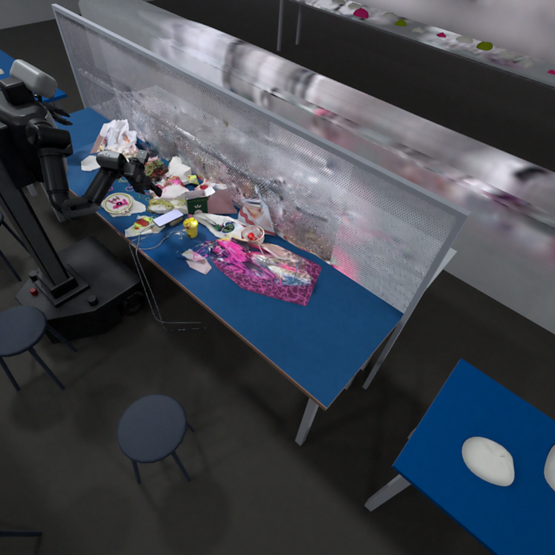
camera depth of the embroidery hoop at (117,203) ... 7.0 ft.
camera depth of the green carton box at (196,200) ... 6.6 ft.
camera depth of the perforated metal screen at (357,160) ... 4.7 ft.
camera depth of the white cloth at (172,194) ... 6.9 ft.
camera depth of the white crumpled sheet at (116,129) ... 8.1 ft.
